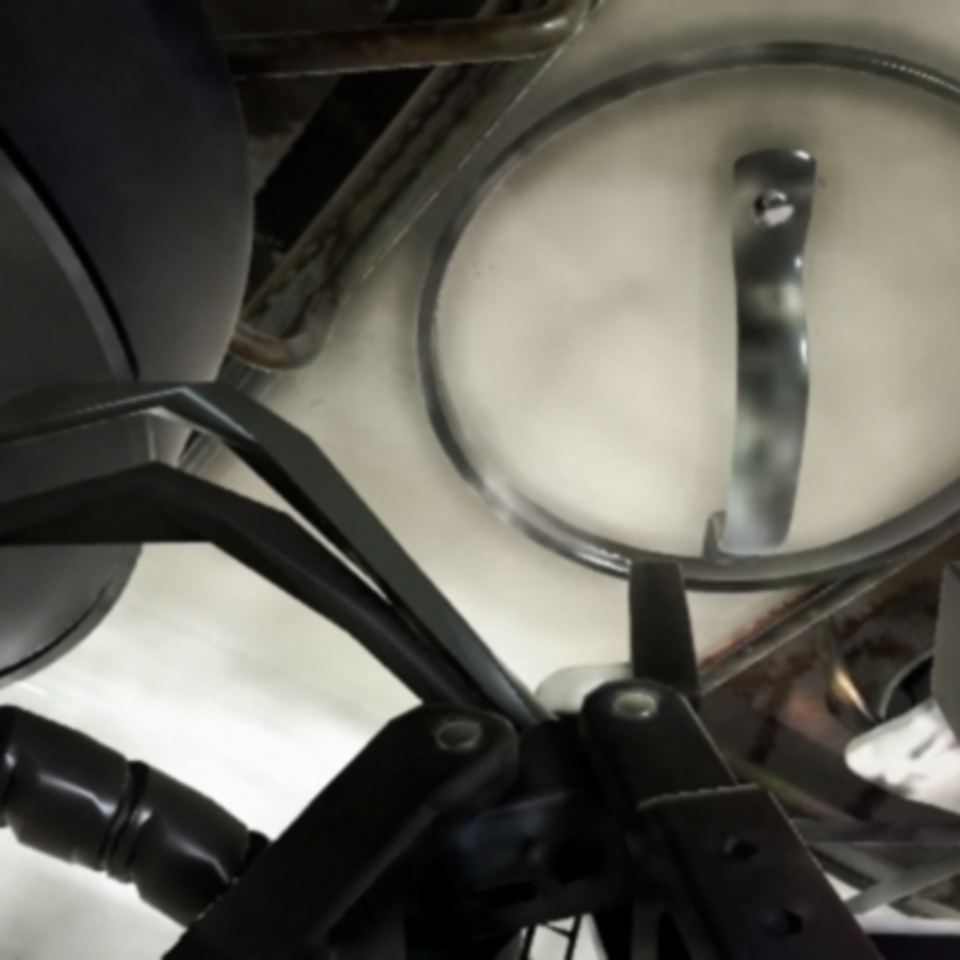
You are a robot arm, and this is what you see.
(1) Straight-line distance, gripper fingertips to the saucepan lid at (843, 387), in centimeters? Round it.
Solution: About 13 cm
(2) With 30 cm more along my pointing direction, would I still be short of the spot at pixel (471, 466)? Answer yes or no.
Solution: No
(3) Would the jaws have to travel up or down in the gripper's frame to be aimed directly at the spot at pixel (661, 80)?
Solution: Up
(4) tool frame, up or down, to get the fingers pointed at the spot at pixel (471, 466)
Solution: Down
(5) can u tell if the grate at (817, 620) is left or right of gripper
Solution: Right
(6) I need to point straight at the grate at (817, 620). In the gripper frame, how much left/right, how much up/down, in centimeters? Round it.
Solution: Right: 4 cm, down: 9 cm
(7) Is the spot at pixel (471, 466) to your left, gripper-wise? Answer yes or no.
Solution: Yes
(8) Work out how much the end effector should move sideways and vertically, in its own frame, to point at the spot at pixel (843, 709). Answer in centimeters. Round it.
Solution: Right: 5 cm, down: 10 cm
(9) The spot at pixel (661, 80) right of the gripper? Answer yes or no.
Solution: No
